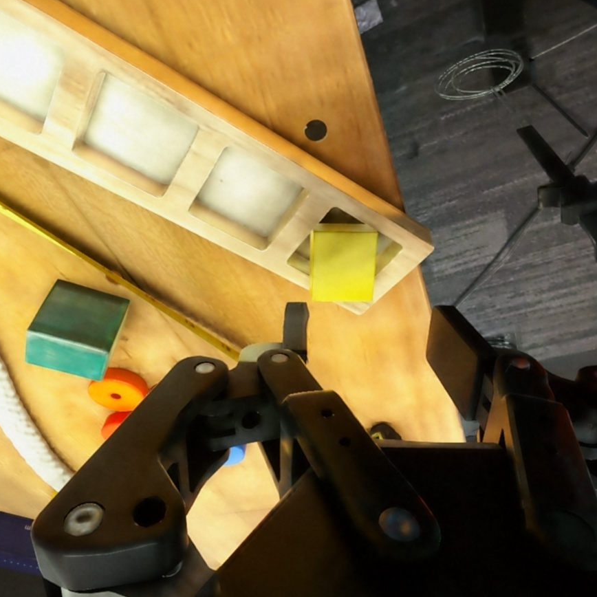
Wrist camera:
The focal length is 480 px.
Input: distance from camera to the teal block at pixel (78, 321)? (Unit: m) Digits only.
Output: 0.238
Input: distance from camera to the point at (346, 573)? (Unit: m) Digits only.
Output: 0.070
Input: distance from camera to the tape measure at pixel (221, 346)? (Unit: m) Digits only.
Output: 0.265
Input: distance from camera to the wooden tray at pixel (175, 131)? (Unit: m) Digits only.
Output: 0.191
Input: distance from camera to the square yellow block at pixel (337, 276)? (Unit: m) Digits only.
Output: 0.213
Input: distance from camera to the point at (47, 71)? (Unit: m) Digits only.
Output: 0.175
